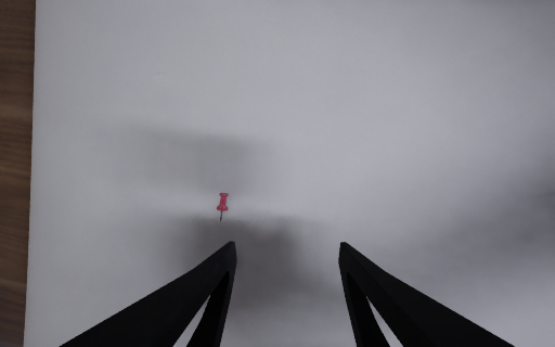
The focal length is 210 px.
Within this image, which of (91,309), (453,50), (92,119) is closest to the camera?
(453,50)

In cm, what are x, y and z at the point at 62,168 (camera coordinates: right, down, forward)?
(-18.0, -0.4, 17.3)

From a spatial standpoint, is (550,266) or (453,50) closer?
(453,50)

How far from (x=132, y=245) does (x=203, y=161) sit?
100mm

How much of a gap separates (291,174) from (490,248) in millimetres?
171

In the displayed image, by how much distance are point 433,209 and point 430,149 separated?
0.158ft

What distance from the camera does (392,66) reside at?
5.82 inches

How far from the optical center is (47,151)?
0.562 feet

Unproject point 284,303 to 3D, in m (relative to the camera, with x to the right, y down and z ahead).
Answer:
(0.006, 0.114, 0.183)

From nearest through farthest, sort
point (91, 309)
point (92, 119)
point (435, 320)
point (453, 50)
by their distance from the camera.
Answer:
point (435, 320)
point (453, 50)
point (92, 119)
point (91, 309)

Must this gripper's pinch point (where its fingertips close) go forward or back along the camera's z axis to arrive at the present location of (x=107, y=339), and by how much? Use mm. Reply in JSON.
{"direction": "back", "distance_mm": 67}

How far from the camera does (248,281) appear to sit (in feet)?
0.59

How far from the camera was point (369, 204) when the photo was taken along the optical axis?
16.5 cm

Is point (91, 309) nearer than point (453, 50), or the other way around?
point (453, 50)

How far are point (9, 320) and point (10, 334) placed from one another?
18 millimetres

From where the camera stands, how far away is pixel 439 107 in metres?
0.15

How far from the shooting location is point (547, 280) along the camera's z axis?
0.17m

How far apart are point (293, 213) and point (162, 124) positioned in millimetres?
126

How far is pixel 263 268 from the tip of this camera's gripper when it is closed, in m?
0.08

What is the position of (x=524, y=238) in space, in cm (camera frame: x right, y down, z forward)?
(19.4, 5.1, 16.3)

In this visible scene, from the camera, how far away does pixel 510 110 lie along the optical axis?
14.8 centimetres

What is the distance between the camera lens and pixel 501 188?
157 mm

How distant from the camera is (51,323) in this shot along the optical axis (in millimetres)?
197

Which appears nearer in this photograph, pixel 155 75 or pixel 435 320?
pixel 435 320

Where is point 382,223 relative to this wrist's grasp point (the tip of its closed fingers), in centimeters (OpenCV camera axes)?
(7.9, -0.1, 5.4)

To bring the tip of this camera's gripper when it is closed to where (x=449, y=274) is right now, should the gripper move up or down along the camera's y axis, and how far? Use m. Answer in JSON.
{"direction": "down", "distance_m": 0.042}

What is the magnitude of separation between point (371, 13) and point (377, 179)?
11.7cm
